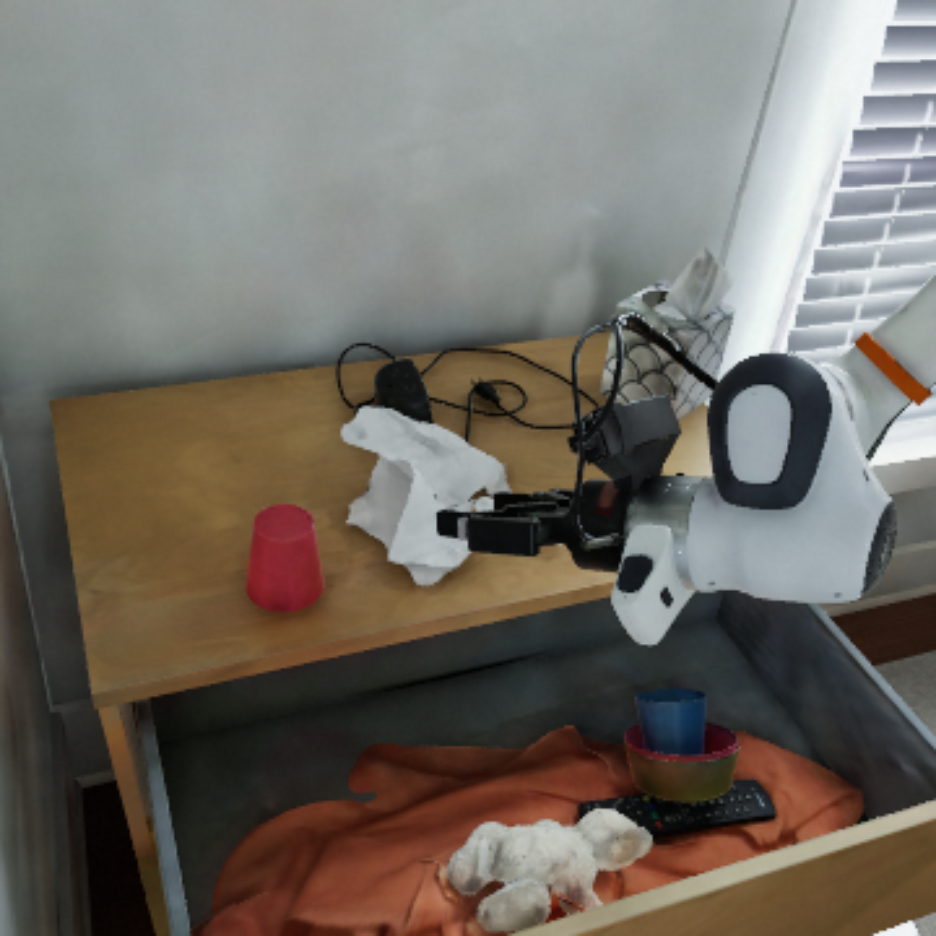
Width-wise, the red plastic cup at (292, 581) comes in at 0.066 m.
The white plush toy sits 0.927 m from the camera.
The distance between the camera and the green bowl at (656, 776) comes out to 1.065 m.
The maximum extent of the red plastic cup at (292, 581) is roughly 0.102 m.
